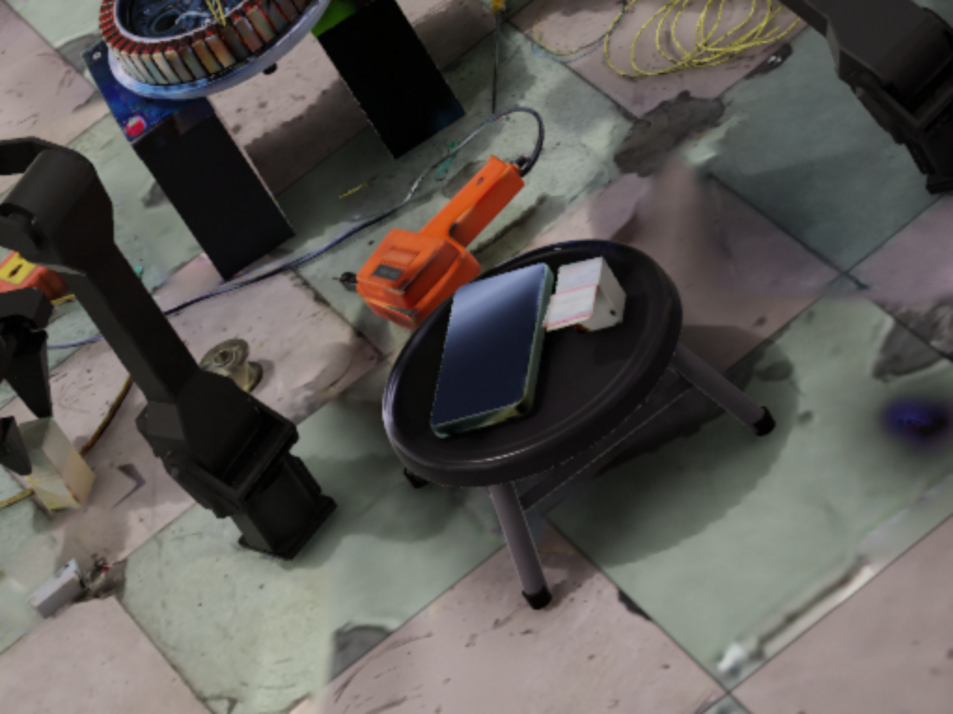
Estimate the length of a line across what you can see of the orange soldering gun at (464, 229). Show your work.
Physical size ≈ 16.8 cm
Edge pixels: (369, 307), (524, 181)
Size in the image = √((524 - 369)² + (307 - 181)²) = 200 px
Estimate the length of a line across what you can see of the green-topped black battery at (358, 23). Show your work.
Physical size ≈ 7.6 cm
Edge pixels: (321, 48), (395, 0)
Size in the image = √((395 - 321)² + (48 - 0)²) = 88 px
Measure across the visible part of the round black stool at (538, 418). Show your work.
Physical size ≈ 22.2 cm
Edge pixels: (452, 486), (682, 308)
Size in the image = √((682 - 452)² + (486 - 308)²) = 291 px
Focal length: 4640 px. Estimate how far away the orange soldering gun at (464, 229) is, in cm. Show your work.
Distance from the camera = focal length × physical size / size in the image = 4640 × 16.8 / 200 = 389.8 cm
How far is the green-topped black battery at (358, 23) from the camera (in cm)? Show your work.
Distance from the camera = focal length × physical size / size in the image = 4640 × 7.6 / 88 = 400.7 cm
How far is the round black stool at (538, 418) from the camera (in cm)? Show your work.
Distance from the camera = focal length × physical size / size in the image = 4640 × 22.2 / 291 = 354.0 cm
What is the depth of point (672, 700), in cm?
337.2
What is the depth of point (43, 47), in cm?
450.9
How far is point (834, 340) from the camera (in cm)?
359.2
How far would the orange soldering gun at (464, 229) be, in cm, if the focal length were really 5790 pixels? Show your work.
Distance from the camera = focal length × physical size / size in the image = 5790 × 16.8 / 200 = 486.4 cm
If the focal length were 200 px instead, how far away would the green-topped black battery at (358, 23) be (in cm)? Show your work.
Distance from the camera = focal length × physical size / size in the image = 200 × 7.6 / 88 = 17.3 cm
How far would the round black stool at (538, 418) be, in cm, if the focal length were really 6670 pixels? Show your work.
Distance from the camera = focal length × physical size / size in the image = 6670 × 22.2 / 291 = 508.8 cm
